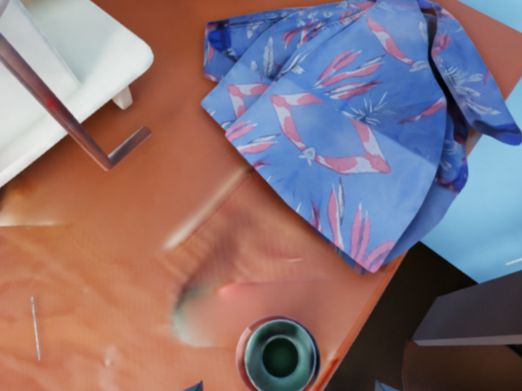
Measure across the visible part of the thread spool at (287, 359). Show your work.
True size ≈ 2.9 cm
Endpoints: (235, 359), (320, 359)
Size in pixels = 320 - 235 = 85 px
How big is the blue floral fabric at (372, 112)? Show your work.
True size ≈ 22.1 cm
Endpoints: (273, 9), (455, 198)
Size in pixels = sqrt((455 - 273)^2 + (198 - 9)^2) = 262 px
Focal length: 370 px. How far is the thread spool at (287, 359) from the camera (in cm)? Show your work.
Distance from the camera = focal length * true size / size in pixels = 370 * 2.9 / 85 = 12.6 cm
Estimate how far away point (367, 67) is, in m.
0.296
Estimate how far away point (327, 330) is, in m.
0.228
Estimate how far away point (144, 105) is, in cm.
29.7
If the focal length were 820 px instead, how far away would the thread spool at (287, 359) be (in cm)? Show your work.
Distance from the camera = focal length * true size / size in pixels = 820 * 2.9 / 85 = 28.0 cm
